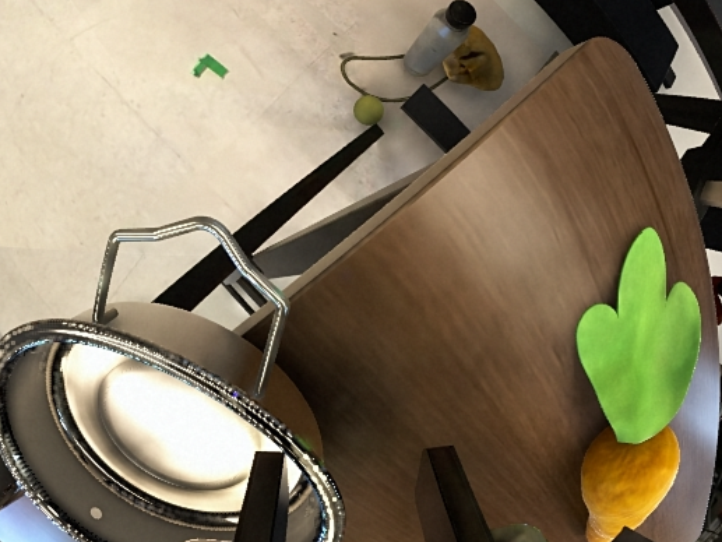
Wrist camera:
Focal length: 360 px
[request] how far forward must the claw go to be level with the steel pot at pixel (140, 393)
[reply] 0.5 inches.
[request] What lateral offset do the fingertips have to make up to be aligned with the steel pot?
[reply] 2.4 inches left.
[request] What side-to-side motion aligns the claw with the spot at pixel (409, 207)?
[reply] 0.5 inches right.
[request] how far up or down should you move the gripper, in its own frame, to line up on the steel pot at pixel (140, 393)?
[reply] 0.5 inches up.
